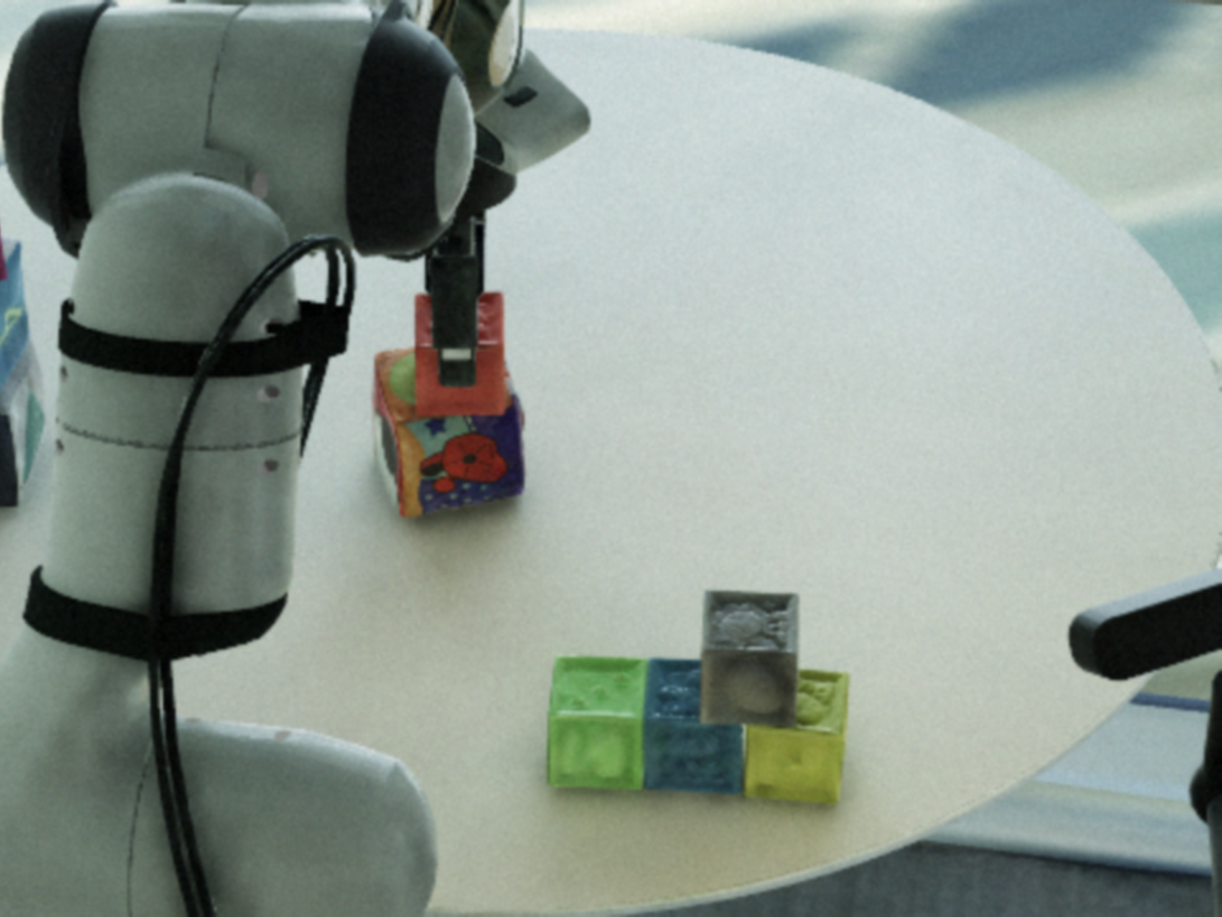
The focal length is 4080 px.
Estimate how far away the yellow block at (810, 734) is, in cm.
230.8
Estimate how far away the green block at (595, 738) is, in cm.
234.0
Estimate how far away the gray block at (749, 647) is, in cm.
229.7
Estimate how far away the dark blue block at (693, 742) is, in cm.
231.8
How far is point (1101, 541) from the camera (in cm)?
250.7
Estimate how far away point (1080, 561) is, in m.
2.49
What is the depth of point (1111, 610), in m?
1.85
